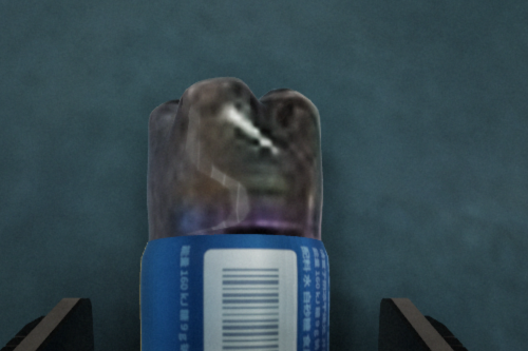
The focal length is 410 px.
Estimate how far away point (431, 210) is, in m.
0.17
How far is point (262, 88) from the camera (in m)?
0.18
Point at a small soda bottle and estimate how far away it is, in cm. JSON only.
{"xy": [232, 249], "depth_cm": 10.4}
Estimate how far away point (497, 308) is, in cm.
15.6
